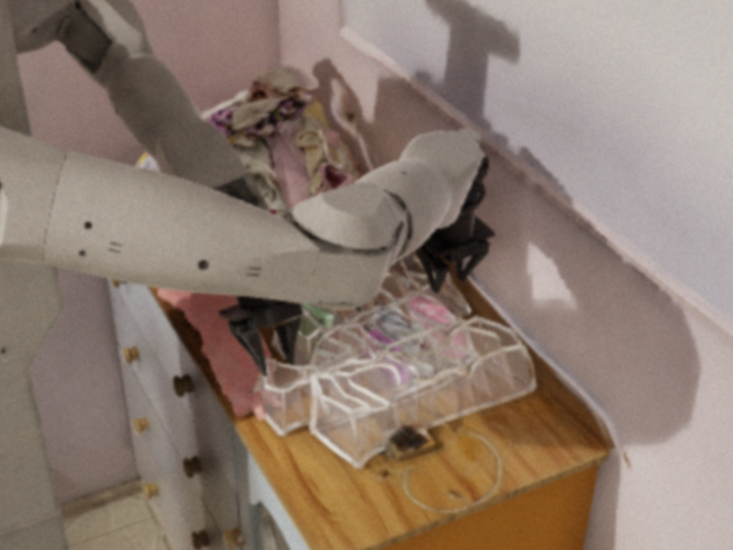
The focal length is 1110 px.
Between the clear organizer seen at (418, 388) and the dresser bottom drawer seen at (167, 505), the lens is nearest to the clear organizer.
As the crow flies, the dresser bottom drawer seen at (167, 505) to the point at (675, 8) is 1.6m.
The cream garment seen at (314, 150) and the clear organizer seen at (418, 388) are 0.5m apart.
